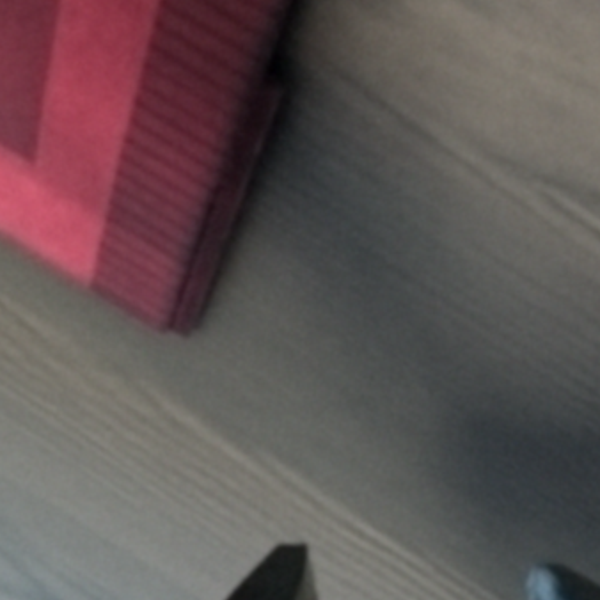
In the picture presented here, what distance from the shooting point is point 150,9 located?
0.27m

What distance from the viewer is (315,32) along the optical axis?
26.9 centimetres

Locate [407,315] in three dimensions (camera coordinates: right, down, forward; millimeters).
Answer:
(36, 5, 318)

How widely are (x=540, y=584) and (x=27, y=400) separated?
1.171ft

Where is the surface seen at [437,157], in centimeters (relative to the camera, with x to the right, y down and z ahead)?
(4.0, -4.1, 27.6)

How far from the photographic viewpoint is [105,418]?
0.43 metres

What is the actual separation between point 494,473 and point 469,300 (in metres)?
0.08

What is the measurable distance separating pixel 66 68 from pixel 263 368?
0.13m

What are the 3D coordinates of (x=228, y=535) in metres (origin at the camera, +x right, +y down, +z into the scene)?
(-0.034, 0.111, 0.452)

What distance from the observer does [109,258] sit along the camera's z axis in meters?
0.34

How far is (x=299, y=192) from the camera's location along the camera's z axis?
30.6cm

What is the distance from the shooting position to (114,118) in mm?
295

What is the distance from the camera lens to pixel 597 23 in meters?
0.23

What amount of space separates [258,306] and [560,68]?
0.14m

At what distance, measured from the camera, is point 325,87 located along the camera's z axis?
0.28 meters

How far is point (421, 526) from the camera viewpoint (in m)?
0.38
